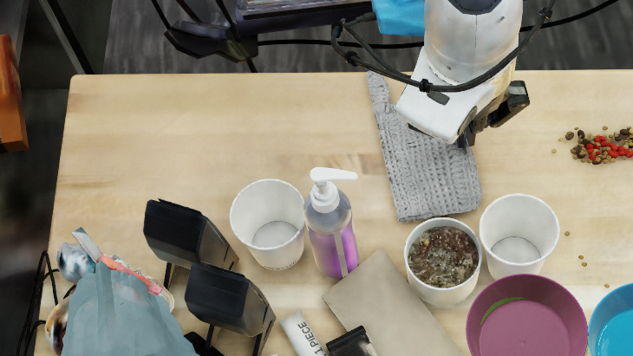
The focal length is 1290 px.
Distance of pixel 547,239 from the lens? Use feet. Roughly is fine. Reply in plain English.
Looks like 4 feet.

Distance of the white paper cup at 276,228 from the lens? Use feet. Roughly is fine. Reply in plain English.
Looks like 5 feet.

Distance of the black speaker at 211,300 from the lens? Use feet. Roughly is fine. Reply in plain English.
Looks like 4 feet.

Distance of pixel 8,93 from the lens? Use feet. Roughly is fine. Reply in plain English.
Looks like 7 feet.

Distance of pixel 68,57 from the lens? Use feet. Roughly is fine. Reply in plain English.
Looks like 8 feet.

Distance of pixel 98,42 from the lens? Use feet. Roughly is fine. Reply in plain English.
Looks like 9 feet.

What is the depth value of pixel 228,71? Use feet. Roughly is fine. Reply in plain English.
Roughly 9 feet.

